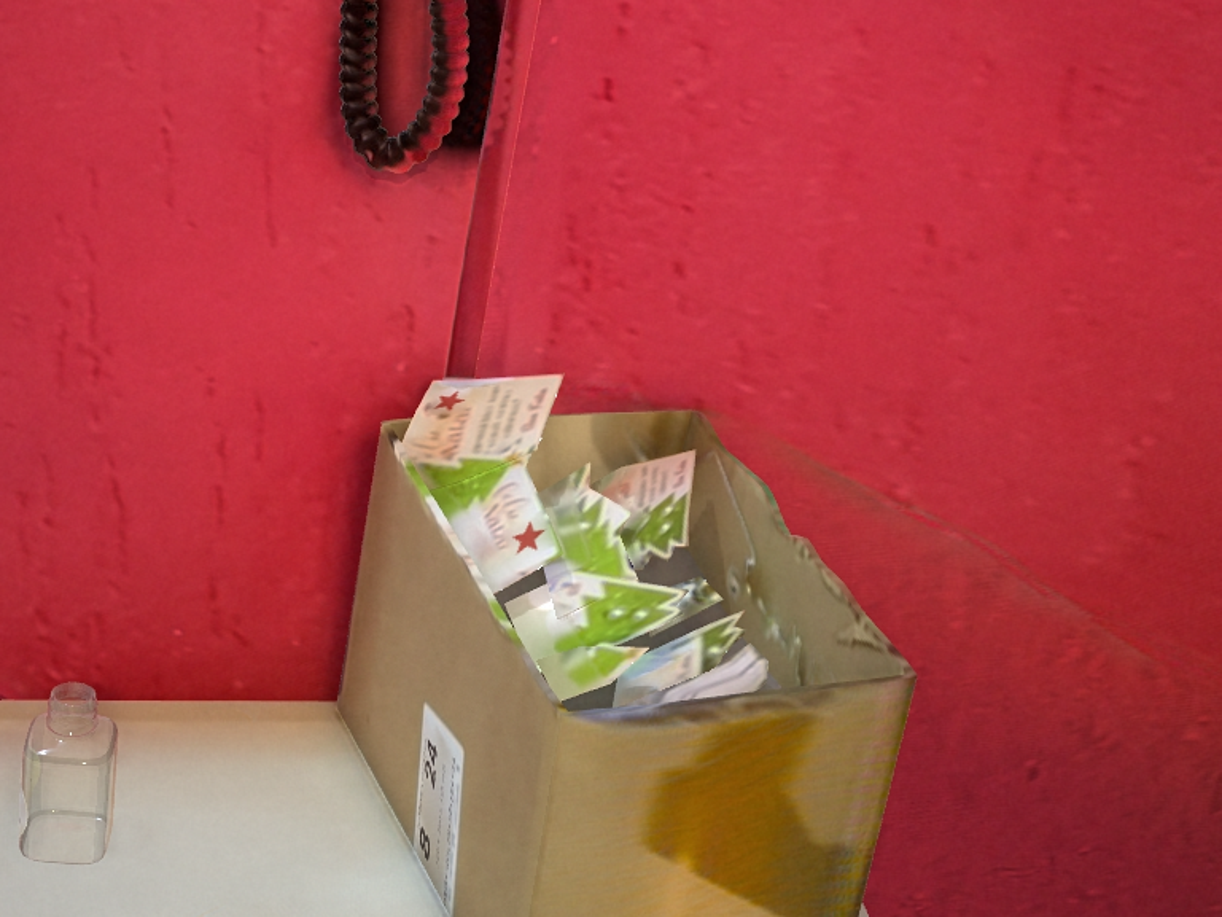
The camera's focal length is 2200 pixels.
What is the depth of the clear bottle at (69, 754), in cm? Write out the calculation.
Real span ≈ 6.0 cm
Endpoints: (63, 862), (73, 683)
Span in pixels = sqrt((73 - 63)^2 + (862 - 683)^2) = 179 px
Depth = focal length * real span / span in pixels = 2200 * 6.0 / 179 = 73.7 cm
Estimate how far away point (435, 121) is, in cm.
73.4
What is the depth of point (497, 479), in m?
0.768
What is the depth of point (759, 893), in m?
0.701
